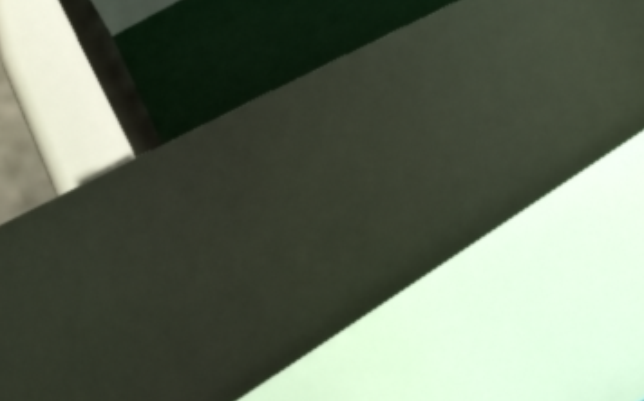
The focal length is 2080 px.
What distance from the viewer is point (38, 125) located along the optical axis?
122.7cm

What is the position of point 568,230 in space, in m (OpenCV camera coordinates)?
(0.060, 0.007, 0.503)

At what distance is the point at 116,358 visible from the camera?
513 millimetres

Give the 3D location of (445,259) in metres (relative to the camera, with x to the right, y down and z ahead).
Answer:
(0.030, 0.014, 0.511)

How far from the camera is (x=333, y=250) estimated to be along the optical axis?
51.7cm

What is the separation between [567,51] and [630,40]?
17mm

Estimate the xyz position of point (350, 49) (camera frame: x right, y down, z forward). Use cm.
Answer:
(0.8, -4.5, 62.3)

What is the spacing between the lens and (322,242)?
51.8 centimetres

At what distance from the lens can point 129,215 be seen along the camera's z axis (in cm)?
53.1

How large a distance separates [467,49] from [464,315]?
0.255 feet

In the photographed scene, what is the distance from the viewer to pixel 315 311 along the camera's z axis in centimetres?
51.0

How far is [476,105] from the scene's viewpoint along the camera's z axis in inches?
20.84

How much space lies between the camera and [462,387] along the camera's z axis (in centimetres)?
48.9

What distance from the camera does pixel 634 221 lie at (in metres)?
0.502
